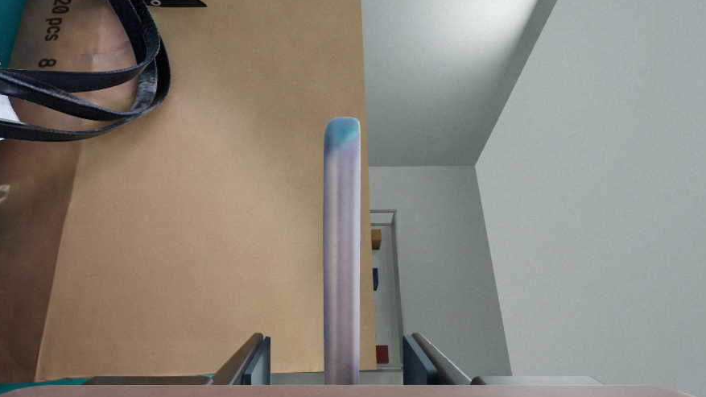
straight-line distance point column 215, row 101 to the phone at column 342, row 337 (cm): 38.3
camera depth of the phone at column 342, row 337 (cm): 14.9
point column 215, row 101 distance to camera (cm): 47.5
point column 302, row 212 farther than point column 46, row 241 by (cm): 8.8
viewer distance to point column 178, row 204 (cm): 42.0
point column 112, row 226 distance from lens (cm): 39.2
